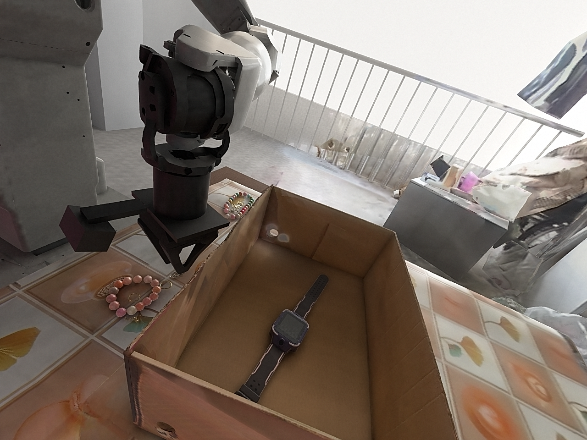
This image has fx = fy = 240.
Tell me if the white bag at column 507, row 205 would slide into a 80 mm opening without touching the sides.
No
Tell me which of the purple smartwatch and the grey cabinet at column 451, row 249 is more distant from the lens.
The grey cabinet
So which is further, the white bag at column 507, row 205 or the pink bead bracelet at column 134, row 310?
The white bag
